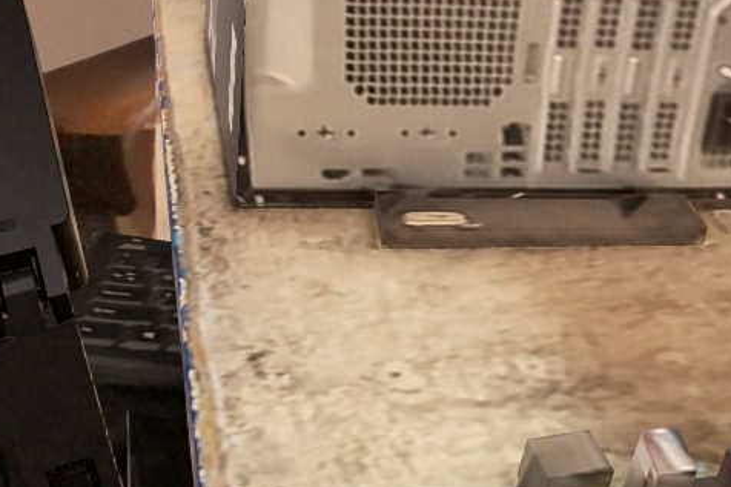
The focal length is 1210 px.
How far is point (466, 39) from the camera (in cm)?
59.3
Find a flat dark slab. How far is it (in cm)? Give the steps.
Pixel: (426, 212)
Opposite edges: (376, 218), (702, 218)
Span in pixels = 702 - 376 = 326 px
True span ~ 17.5 cm
Distance = focal length * true span / span in pixels = 1210 * 17.5 / 326 = 65.0 cm
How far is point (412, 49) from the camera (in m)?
0.591
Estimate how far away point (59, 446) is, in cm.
38.8
